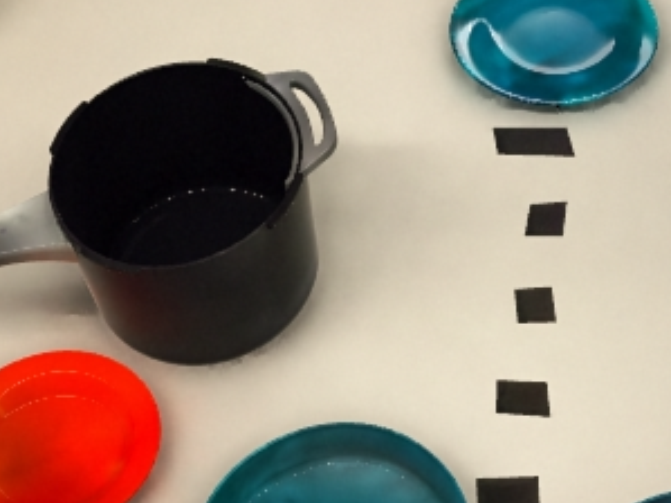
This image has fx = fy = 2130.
Q: How far away from the viewer does the small red plate at <90, 456> sit?
Options: 1549 mm | 940 mm
A: 940 mm
Q: Give the depth of the surface at <84, 209> relative to the camera.
Options: 981 mm | 1825 mm | 283 mm | 527 mm
A: 981 mm
Q: From the camera, how far is the black pot at <171, 203>?
Options: 1023 mm | 2181 mm
A: 1023 mm
Q: Distance of the surface at <348, 25> from the lens?
Options: 602 mm | 1089 mm
A: 1089 mm
Q: the depth at the shiny teal disc at <598, 39>?
Options: 1496 mm | 1057 mm
A: 1057 mm
Q: Tell me the distance from the viewpoint to the surface at <616, 97>.
Options: 1038 mm | 535 mm
A: 1038 mm
Q: what's the real distance the surface at <616, 97> to the shiny teal disc at <598, 39>
Options: 25 mm | 36 mm
A: 36 mm
